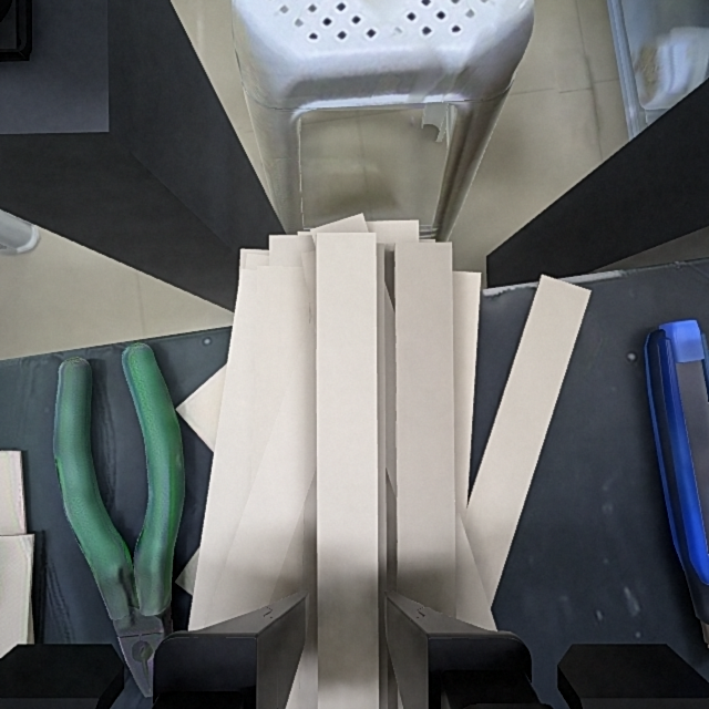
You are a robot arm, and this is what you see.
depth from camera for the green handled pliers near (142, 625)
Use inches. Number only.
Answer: 7.7
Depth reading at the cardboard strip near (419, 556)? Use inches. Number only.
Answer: 7.5
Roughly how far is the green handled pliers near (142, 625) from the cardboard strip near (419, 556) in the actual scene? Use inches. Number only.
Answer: 5.3
